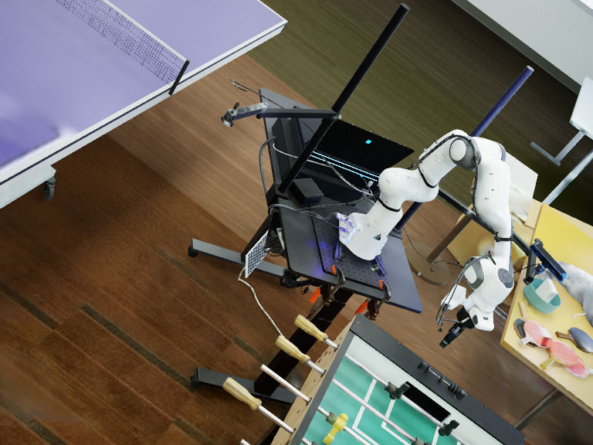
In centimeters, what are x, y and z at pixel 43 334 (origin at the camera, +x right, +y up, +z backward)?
(-99.3, -43.8, -329.4)

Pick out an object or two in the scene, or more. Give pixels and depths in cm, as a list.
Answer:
- foosball rod (360, 401): 270.9 cm
- clamp (326, 295): 309.9 cm
- red paddle (559, 355): 362.3 cm

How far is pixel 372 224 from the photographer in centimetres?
311.8

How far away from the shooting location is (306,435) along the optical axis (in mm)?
2593

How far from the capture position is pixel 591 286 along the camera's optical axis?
13.565 ft

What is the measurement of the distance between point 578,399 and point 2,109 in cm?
255.3

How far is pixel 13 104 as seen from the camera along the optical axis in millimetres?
2978

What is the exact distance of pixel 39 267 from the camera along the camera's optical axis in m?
3.526

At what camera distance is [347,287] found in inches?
122.02

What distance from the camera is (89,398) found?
3.193 meters

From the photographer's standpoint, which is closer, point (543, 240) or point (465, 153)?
point (465, 153)

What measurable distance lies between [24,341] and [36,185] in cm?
80.0

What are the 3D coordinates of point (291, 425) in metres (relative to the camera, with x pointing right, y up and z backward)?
(-0.016, -0.630, -2.606)

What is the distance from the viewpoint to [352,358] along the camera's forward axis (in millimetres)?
2836

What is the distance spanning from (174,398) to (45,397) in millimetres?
537

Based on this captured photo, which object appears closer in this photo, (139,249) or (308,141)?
(308,141)

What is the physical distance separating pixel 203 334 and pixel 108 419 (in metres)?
0.695

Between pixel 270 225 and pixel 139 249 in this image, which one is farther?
pixel 139 249
